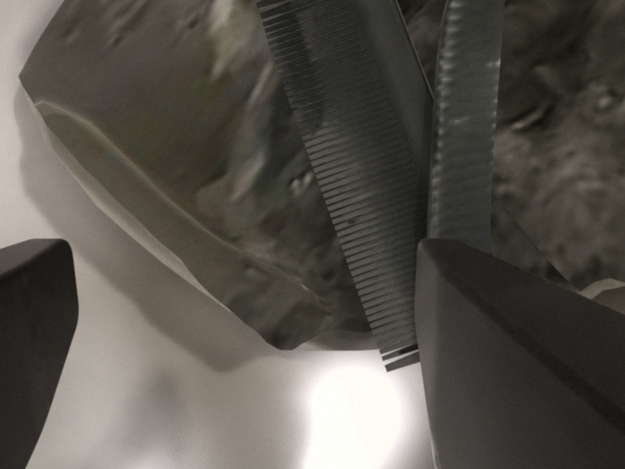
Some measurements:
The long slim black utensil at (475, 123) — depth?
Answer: Around 15.7 cm
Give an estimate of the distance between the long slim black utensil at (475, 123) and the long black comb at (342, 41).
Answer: Around 3.5 cm
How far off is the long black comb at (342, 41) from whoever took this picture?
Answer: Around 16.4 cm
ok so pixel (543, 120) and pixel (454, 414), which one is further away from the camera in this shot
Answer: Pixel (543, 120)
